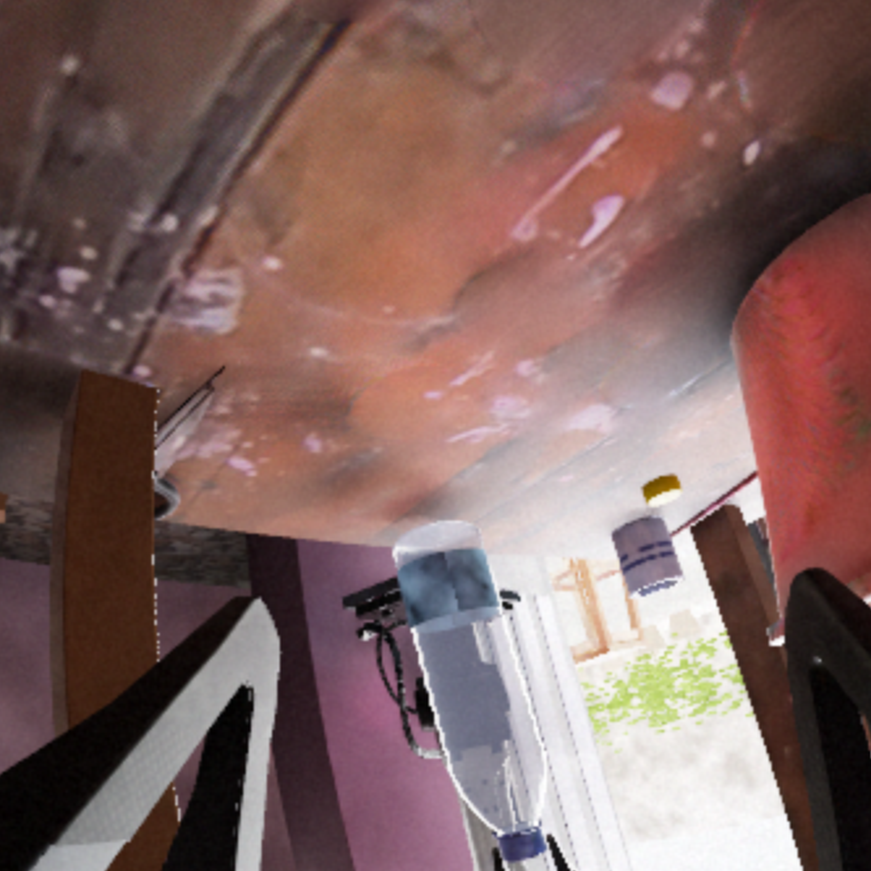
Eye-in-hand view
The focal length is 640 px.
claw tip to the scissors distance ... 21.8 cm.
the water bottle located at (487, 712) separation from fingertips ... 28.4 cm.
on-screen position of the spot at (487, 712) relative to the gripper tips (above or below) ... Below.
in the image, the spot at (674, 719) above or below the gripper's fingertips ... Below.
